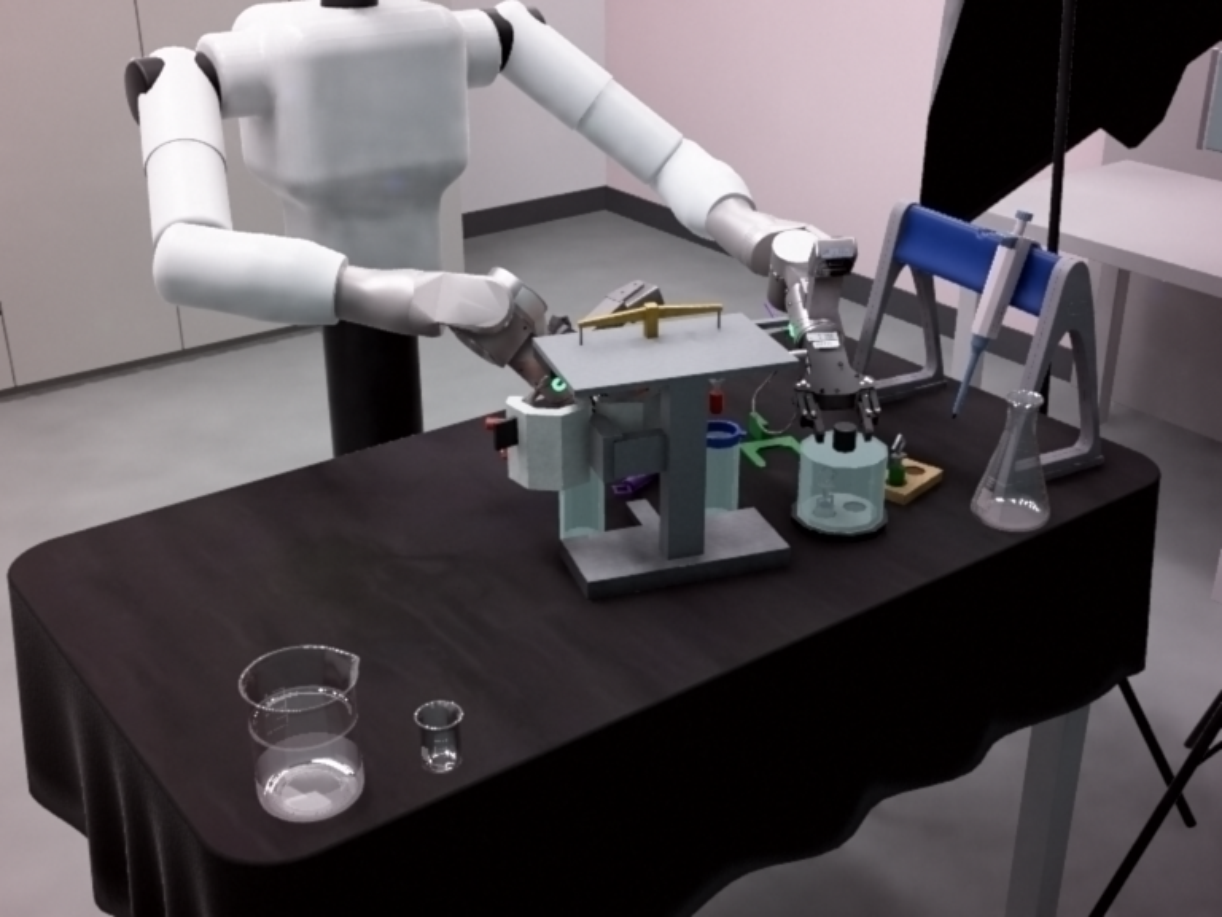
To fit around the large clear beaker at (x=315, y=782), the fingers should spread 0.08 metres.
The longest visible dimension of the large clear beaker at (x=315, y=782) is 0.14 metres.
Of the small clear beaker at (x=438, y=737) and the clear conical flask, the shallower in depth is the small clear beaker.
Looking at the large clear beaker at (x=315, y=782) and the pale teal rounded vessel, the one further back is the pale teal rounded vessel.
